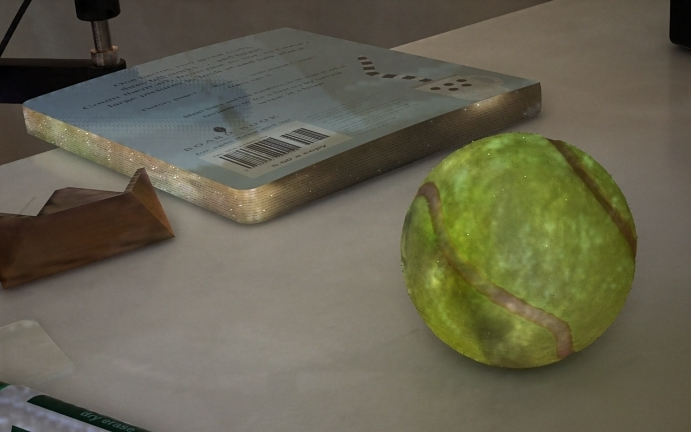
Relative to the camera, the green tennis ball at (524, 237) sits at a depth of 30.1 centimetres.
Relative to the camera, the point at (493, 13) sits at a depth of 89.5 centimetres.
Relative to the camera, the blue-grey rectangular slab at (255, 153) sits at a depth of 47.2 centimetres.
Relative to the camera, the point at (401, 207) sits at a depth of 44.9 centimetres.
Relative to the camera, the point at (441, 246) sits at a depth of 31.0 centimetres.
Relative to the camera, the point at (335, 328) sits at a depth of 36.6 centimetres.
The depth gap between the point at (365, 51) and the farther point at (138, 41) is 73.4 centimetres.
